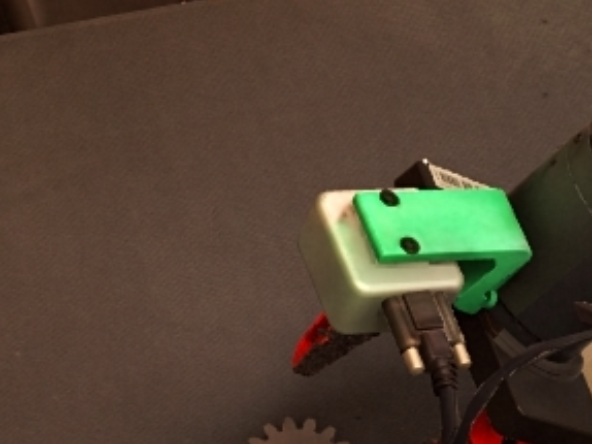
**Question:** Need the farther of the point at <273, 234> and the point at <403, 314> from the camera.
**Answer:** point at <273, 234>

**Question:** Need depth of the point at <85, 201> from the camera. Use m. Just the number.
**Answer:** 1.24

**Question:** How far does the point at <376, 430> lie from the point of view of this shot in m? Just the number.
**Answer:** 1.18

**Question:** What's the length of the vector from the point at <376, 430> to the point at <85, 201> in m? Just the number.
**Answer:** 0.15

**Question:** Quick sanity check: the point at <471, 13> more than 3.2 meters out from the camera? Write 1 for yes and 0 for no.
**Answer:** 0

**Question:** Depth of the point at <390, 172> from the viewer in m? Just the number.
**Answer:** 1.26

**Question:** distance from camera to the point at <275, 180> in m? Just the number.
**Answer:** 1.25

